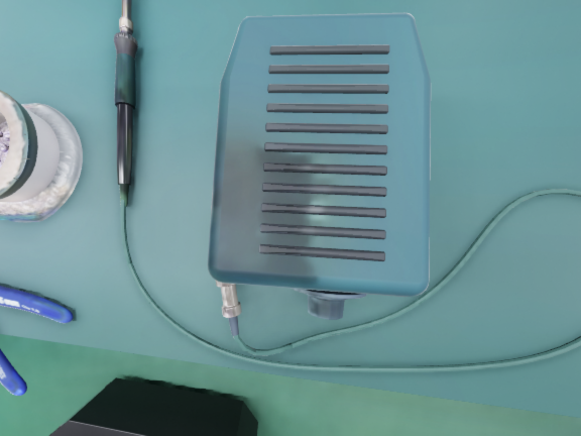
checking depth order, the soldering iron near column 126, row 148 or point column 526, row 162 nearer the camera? The soldering iron near column 126, row 148.
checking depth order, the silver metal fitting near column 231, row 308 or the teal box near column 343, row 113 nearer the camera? The teal box.
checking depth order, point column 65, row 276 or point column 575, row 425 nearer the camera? Point column 65, row 276.
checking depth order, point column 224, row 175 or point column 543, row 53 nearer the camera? Point column 224, row 175.
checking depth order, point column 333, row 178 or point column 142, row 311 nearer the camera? Point column 333, row 178.
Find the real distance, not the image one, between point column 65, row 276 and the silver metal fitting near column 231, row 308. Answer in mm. 178 millimetres.
